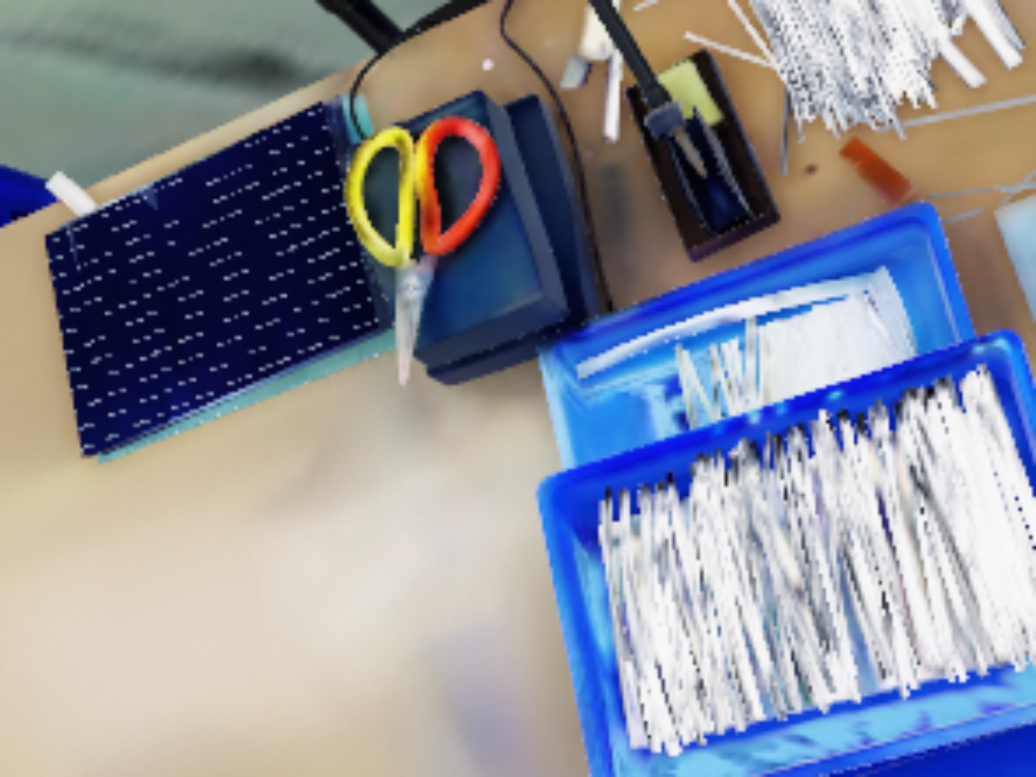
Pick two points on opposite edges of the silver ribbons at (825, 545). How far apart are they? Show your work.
Real size ≈ 18.2 cm
Edges: (799, 424), (859, 699)
Size in pixels = √((859 − 799)² + (699 − 424)²) = 281 px
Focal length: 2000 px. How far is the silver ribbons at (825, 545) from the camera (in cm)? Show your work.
Depth = focal length × real size ÷ size in pixels = 2000 × 18.2 ÷ 281 = 129.5 cm
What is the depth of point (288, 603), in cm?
151.7
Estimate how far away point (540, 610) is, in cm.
143.1
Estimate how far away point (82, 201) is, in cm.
170.9
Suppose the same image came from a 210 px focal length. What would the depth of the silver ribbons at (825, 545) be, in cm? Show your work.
Depth = focal length × real size ÷ size in pixels = 210 × 18.2 ÷ 281 = 13.6 cm
